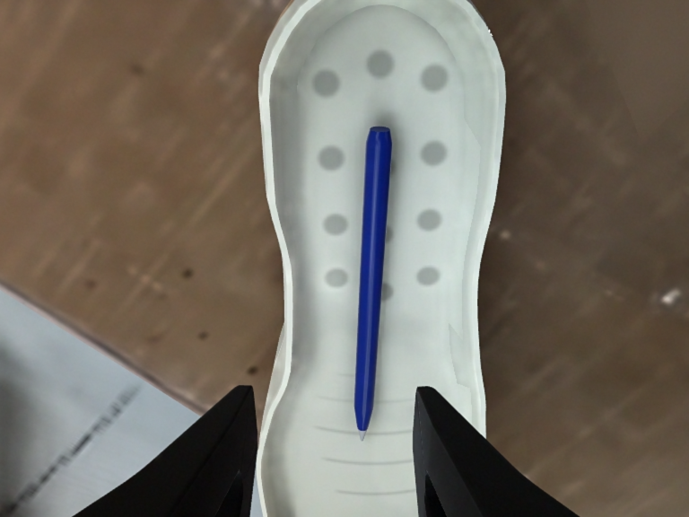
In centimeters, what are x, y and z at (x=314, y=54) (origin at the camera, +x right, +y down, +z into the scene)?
(-0.9, -5.8, 15.0)

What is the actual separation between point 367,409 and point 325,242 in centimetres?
7.3

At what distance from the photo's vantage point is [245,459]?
8.8cm

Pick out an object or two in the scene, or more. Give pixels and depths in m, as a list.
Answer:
- blue pen (376, 171): 0.157 m

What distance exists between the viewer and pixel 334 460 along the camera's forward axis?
228 mm

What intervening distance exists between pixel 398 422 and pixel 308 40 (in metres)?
0.15

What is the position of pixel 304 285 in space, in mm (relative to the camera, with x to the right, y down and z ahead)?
(-14, 9, 182)

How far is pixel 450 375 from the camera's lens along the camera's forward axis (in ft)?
0.68

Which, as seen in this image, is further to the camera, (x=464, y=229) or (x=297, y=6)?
(x=464, y=229)

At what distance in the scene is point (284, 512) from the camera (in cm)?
23.7

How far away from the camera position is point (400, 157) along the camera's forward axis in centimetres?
16.3

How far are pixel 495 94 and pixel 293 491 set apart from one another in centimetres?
18.5

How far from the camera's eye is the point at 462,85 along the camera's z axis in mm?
154

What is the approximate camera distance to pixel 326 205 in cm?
17.0

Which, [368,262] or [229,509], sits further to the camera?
[368,262]

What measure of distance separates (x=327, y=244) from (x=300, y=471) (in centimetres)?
11.2

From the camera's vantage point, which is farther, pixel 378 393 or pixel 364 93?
pixel 378 393

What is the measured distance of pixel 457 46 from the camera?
147 mm
